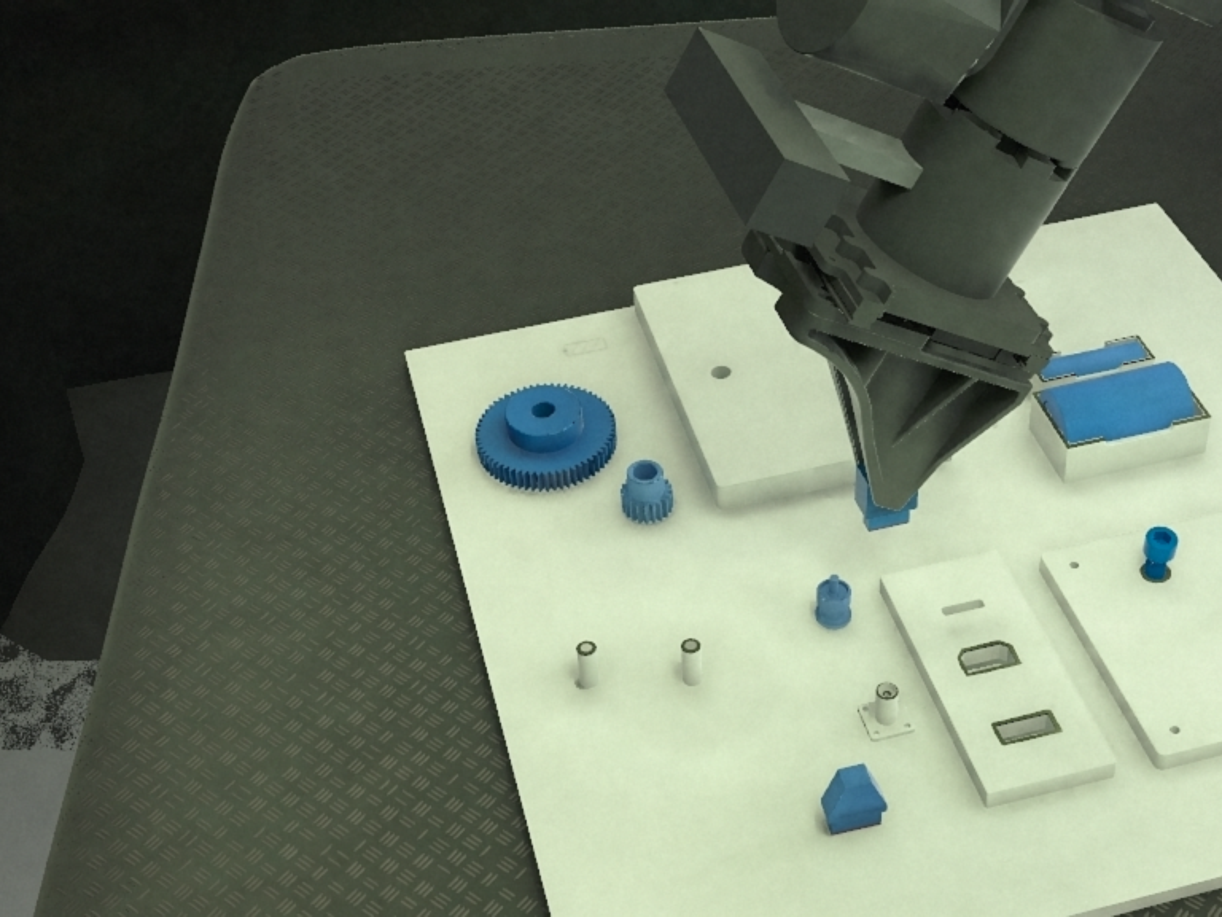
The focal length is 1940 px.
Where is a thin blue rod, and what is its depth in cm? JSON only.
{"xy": [1093, 366], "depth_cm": 86.3}
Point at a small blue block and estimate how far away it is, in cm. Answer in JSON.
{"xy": [848, 792], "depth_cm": 67.5}
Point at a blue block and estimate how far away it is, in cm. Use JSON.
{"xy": [863, 500], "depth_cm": 74.2}
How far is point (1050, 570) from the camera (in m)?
0.773
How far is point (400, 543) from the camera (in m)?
0.829
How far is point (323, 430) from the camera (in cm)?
88.8
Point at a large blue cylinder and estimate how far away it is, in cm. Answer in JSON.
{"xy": [1114, 403], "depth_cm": 81.6}
